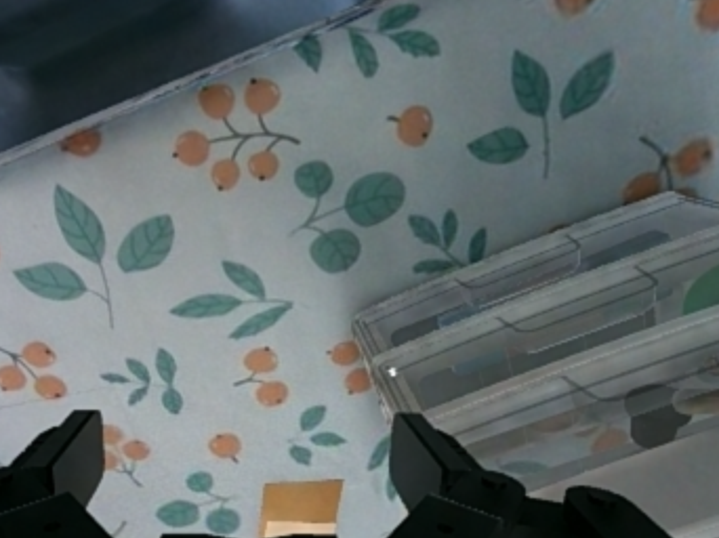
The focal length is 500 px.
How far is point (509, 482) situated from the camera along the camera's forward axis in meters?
0.106

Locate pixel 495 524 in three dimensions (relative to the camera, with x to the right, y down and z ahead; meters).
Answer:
(0.021, 0.042, 0.081)

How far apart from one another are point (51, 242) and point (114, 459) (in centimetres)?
17.6

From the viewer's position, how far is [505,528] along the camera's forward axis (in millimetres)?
88

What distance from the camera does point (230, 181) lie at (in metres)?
0.299

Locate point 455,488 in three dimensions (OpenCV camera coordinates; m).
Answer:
(0.018, 0.045, 0.101)

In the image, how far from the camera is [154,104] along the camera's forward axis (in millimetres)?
276

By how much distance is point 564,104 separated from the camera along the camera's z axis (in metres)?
0.332

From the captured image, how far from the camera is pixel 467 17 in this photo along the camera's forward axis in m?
0.304

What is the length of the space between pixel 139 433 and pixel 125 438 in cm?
1.2

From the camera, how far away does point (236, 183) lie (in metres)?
0.301

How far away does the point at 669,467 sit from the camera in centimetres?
17.8

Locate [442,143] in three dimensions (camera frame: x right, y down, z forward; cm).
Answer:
(4.1, -6.9, 32.3)

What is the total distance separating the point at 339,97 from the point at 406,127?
43 millimetres

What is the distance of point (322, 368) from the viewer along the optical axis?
0.355m
